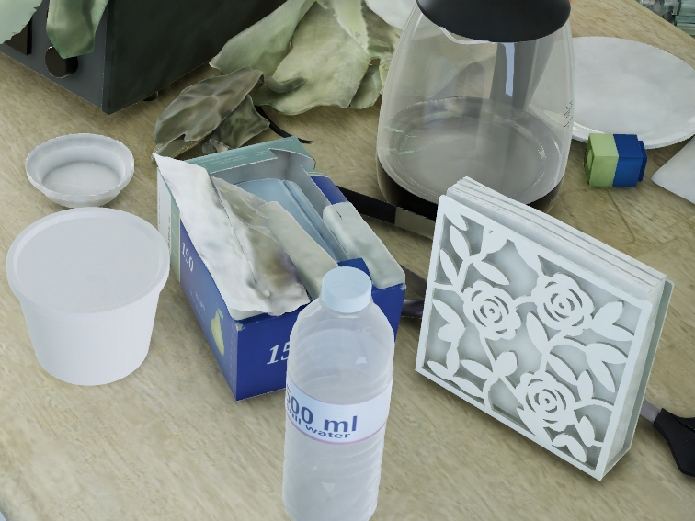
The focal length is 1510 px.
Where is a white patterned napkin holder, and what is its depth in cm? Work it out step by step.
Location: (492, 327)
Edge pixels: (424, 301), (646, 384)
Size in pixels = sqrt((646 - 424)**2 + (384 - 301)**2) = 237 px
True size ~ 15.8 cm
Depth = focal length * true size / size in pixels = 1510 * 15.8 / 237 = 100.7 cm
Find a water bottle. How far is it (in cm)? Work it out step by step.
Location: (344, 373)
Edge pixels: (285, 392), (390, 397)
Size in pixels = sqrt((390 - 285)**2 + (397 - 392)**2) = 105 px
True size ~ 6.3 cm
Depth = focal length * true size / size in pixels = 1510 * 6.3 / 105 = 90.6 cm
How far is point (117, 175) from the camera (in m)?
1.26
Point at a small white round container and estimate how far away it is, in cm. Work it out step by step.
Location: (55, 163)
Edge pixels: (26, 174), (134, 166)
Size in pixels = sqrt((134 - 26)**2 + (174 - 166)**2) = 108 px
True size ~ 8.8 cm
Depth = focal length * true size / size in pixels = 1510 * 8.8 / 108 = 123.0 cm
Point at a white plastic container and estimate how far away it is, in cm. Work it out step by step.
Location: (79, 301)
Edge pixels: (67, 209), (128, 373)
Size in pixels = sqrt((128 - 67)**2 + (373 - 209)**2) = 175 px
True size ~ 12.7 cm
Depth = focal length * true size / size in pixels = 1510 * 12.7 / 175 = 109.6 cm
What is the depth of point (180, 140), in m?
1.26
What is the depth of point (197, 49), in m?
1.35
